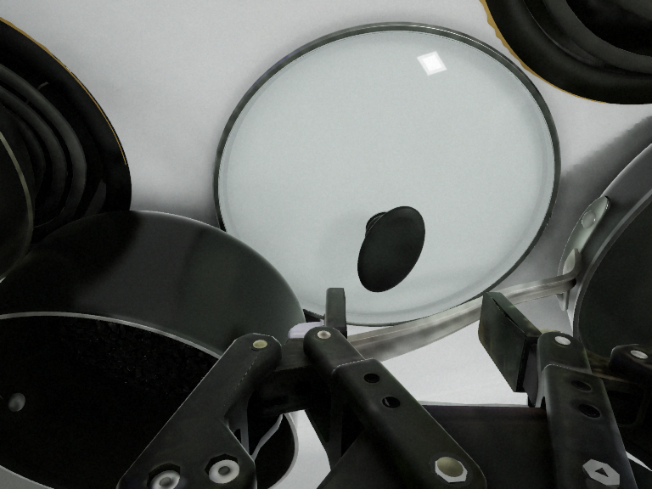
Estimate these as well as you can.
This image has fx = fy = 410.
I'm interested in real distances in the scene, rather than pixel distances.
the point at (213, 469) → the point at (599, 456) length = 2.7 inches
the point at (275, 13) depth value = 8.7 inches
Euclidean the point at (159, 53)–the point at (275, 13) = 2.8 inches
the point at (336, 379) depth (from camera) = 3.9 inches
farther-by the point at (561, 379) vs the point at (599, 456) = 0.8 inches
